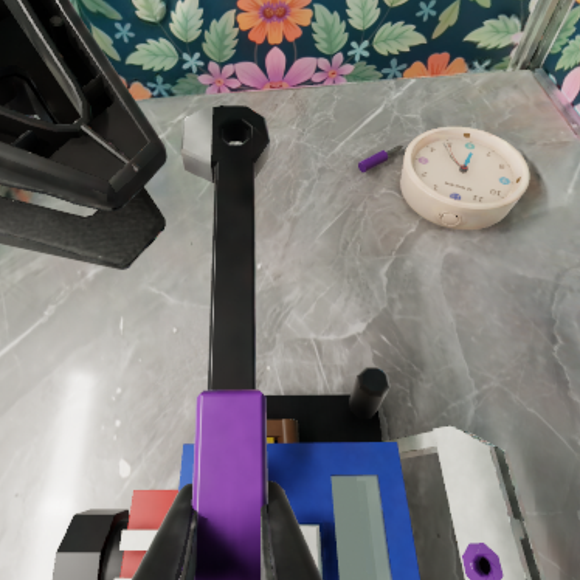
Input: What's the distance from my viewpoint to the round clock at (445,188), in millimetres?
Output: That's 461 millimetres.
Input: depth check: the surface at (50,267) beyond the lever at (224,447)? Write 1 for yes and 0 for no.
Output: 1
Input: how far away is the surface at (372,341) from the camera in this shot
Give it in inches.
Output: Looks like 15.9 inches.
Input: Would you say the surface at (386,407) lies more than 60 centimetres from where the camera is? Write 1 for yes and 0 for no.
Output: 0
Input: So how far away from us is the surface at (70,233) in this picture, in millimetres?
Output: Close to 91 millimetres.
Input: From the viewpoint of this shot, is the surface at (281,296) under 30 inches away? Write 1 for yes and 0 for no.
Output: 1
